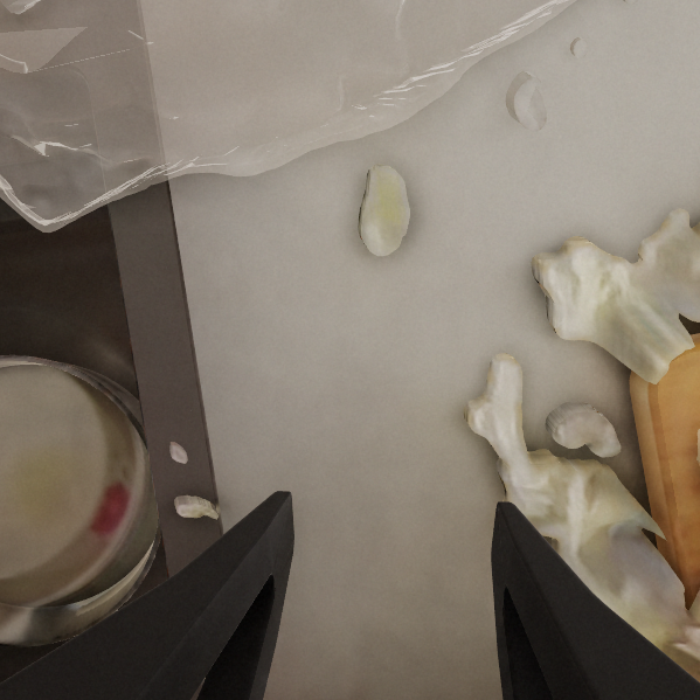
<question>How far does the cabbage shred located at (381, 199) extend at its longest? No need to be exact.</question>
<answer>0.03 meters</answer>
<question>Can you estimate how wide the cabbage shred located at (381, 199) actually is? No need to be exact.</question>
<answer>0.02 meters</answer>
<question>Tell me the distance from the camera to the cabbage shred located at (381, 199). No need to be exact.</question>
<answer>0.19 meters</answer>
